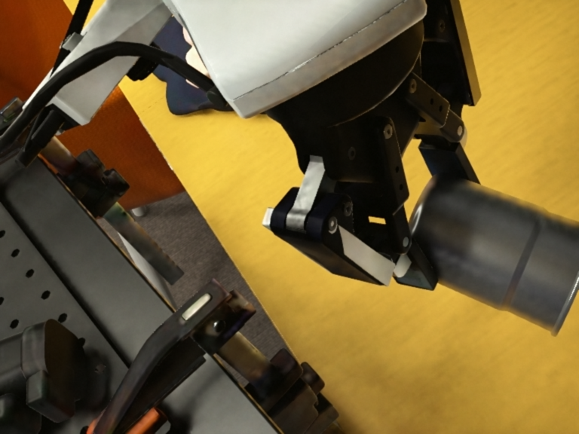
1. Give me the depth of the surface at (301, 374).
19.0 inches
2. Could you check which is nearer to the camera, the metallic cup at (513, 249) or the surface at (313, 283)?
the metallic cup at (513, 249)
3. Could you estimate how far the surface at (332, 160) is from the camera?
12.8 inches
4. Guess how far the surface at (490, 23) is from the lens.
29.5 inches
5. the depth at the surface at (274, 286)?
26.5 inches
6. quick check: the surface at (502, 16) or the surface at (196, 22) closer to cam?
the surface at (196, 22)
